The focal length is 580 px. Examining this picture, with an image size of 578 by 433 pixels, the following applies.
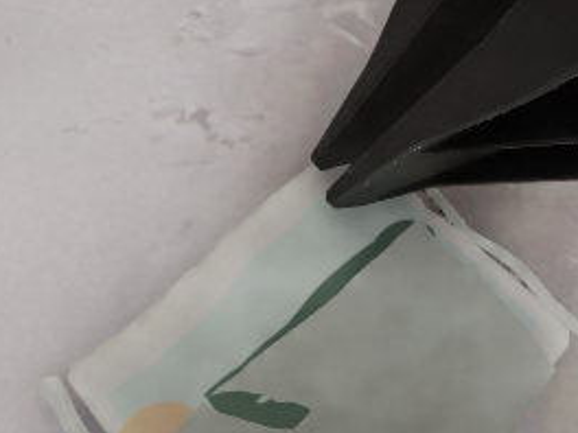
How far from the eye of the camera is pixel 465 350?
145mm

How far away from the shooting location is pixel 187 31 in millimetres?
239

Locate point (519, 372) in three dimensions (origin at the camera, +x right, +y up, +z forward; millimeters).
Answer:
(57, -38, 140)

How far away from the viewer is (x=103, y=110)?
0.740 ft

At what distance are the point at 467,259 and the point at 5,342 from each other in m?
0.14

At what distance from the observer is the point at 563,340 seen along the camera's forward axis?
150mm

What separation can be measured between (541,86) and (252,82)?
149mm

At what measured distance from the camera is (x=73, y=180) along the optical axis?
21.5cm

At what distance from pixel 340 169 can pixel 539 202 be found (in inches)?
3.40

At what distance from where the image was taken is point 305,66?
231 millimetres

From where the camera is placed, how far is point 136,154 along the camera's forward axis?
21.8 centimetres

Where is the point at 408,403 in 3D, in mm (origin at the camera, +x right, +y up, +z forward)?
(30, -45, 142)

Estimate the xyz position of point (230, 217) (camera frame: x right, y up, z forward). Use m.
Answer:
(-0.019, 0.001, 0.207)

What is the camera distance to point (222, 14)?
0.24 meters

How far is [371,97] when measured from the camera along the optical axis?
0.455ft
